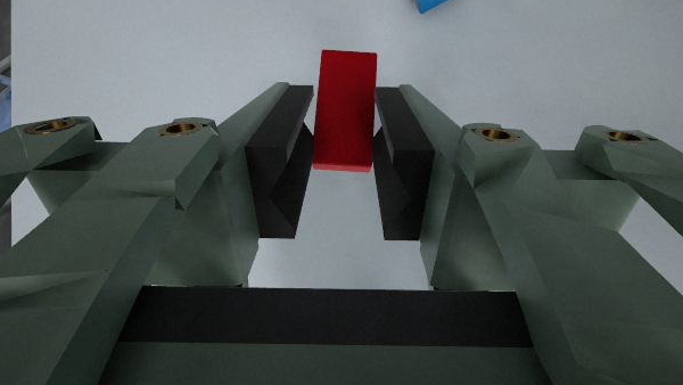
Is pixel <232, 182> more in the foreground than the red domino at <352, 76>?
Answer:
yep
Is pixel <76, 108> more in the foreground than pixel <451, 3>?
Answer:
nope
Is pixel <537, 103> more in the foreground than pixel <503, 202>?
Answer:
nope
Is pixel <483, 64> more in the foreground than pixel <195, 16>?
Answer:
yep
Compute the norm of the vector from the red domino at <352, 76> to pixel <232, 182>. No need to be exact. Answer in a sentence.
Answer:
That's roughly 7 cm.
